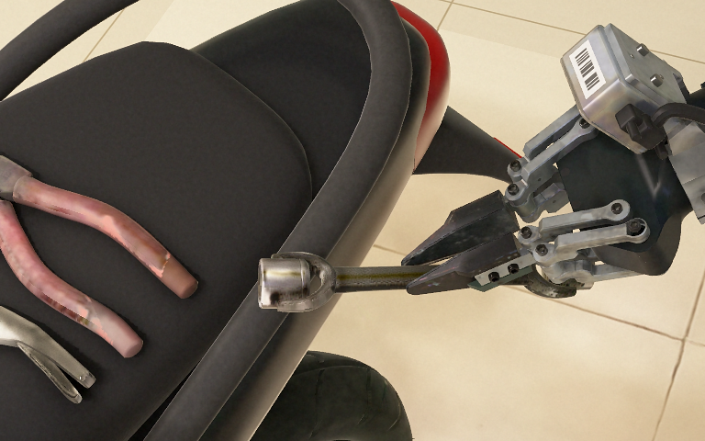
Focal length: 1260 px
depth from camera for the silver locking pliers at (47,351)
Reply in plain English. -> It's roughly 63.3 centimetres from the lens.
The red-handled pliers at (75,208) are less than 90 centimetres from camera, true? Return a boolean. -> True
Find which of point (361,399) and point (103,44) lies farther from the camera. Reply in plain English. -> Point (103,44) is the more distant one.
Check: point (133,220) nearer than 44 centimetres to camera? Return a boolean. -> False
How far away does point (464,9) sit from the point where this was shot? Reply in plain English. -> It's about 202.5 centimetres away.
What is the direct line distance between the silver locking pliers at (47,351) and the red-handled pliers at (75,208)? Reply in plain English. -> Straight line: 9.1 centimetres.
What's the camera's distance to point (341,395)? Reply in plain English. -> The depth is 105.1 centimetres.
